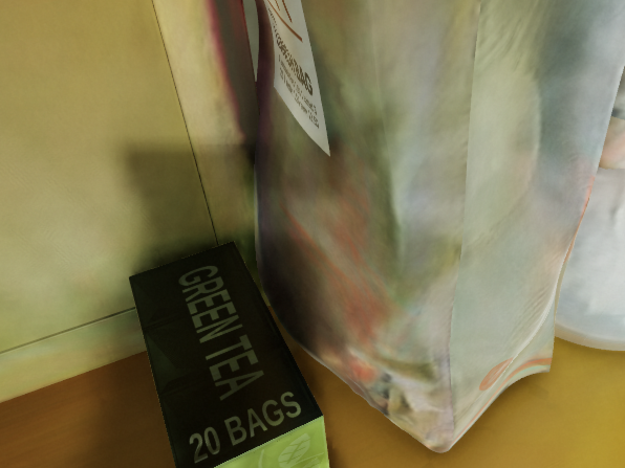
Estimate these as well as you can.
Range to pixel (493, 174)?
The depth is 18.6 centimeters.
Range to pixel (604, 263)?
The depth is 26.5 centimeters.
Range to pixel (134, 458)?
The depth is 28.4 centimeters.
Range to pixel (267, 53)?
The depth is 25.0 centimeters.
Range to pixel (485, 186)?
The depth is 18.3 centimeters.
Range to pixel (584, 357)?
The depth is 31.8 centimeters.
